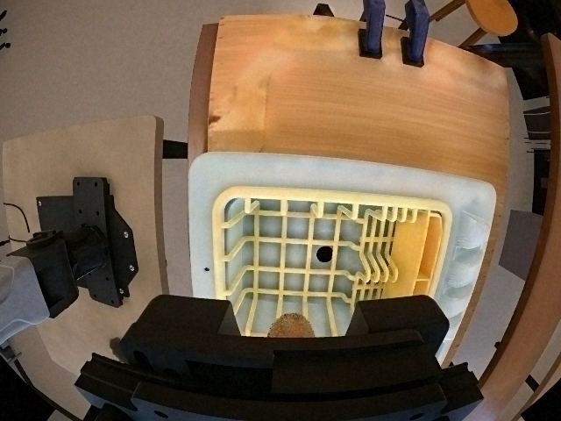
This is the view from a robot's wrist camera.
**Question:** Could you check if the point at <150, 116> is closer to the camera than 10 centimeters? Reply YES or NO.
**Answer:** NO

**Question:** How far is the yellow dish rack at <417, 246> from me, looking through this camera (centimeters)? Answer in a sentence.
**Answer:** Looking through the camera, the yellow dish rack at <417, 246> is about 17.3 centimeters away.

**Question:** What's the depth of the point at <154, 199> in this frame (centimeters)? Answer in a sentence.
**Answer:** From the viewpoint of this photo, the point at <154, 199> is 28.8 centimeters away.

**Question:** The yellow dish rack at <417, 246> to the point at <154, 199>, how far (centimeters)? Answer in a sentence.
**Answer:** The distance from the yellow dish rack at <417, 246> to the point at <154, 199> is 29.3 centimeters.

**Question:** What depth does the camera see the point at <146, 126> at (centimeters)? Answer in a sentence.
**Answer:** Looking through the camera, the point at <146, 126> is about 26.9 centimeters away.

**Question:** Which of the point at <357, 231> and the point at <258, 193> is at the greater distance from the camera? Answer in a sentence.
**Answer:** Of the point at <357, 231> and the point at <258, 193>, the one sitting further away is the point at <357, 231>.

